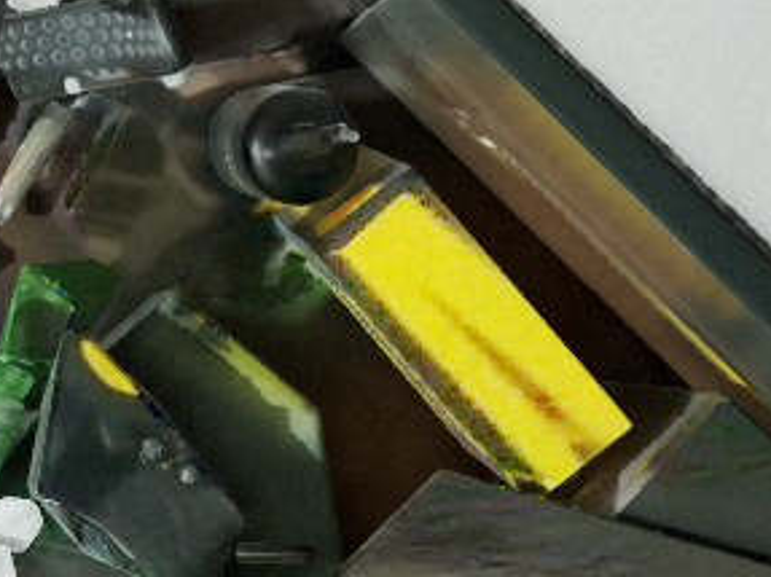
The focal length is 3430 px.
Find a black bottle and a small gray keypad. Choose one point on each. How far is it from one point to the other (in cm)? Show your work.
Black bottle: pixel (291, 156), depth ≈ 107.4 cm
Small gray keypad: pixel (89, 41), depth ≈ 115.5 cm
Gap in the image plane ≈ 7.0 cm
Depth gap = 115.5 - 107.4 = 8.1 cm
Distance = √(gap in the image plane² + depth gap²) = √(7.0² + 8.1²) = 10.7 cm
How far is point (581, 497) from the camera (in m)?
1.097
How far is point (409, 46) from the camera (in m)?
1.054
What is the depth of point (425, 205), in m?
1.057
